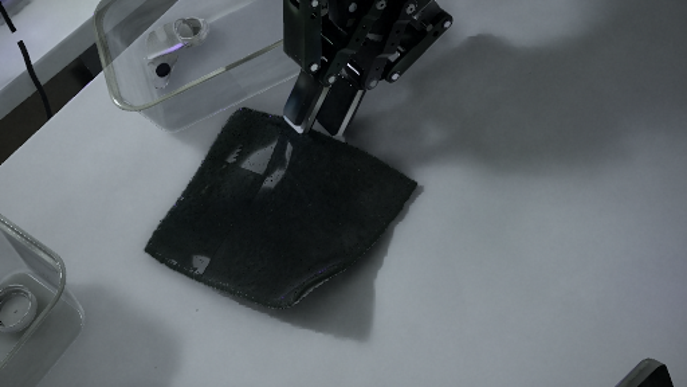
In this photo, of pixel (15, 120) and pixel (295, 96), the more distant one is pixel (15, 120).
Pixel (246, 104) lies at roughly 104.6 centimeters from the camera.
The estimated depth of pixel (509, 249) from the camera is 91.5 centimeters.
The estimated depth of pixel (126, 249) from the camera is 101.4 centimeters.
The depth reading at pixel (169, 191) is 102.8 centimeters.
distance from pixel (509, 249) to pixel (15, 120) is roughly 81.3 centimeters
